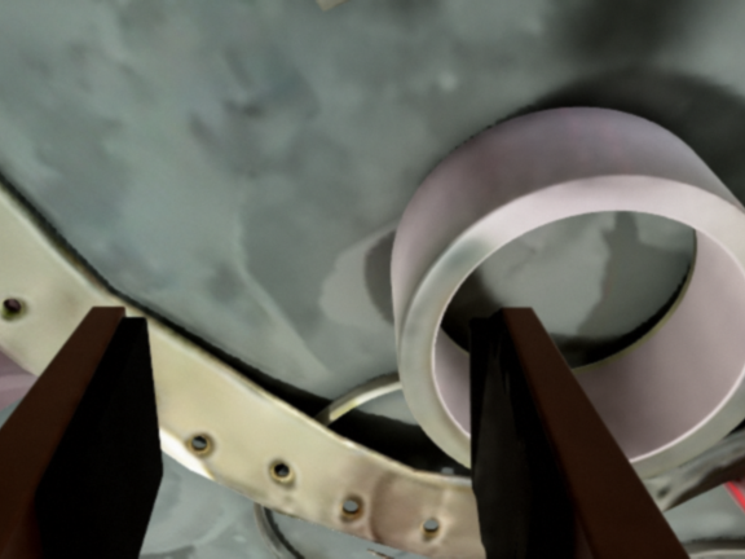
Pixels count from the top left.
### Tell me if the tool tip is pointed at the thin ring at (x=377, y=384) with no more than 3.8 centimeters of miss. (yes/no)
No

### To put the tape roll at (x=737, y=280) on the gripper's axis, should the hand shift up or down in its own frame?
Down

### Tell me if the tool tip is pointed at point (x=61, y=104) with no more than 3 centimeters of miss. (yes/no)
No

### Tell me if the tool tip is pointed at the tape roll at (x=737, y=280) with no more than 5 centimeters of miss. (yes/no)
No

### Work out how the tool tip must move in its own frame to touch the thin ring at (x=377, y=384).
1.6 centimeters to the right, 8.8 centimeters down, 14.3 centimeters forward

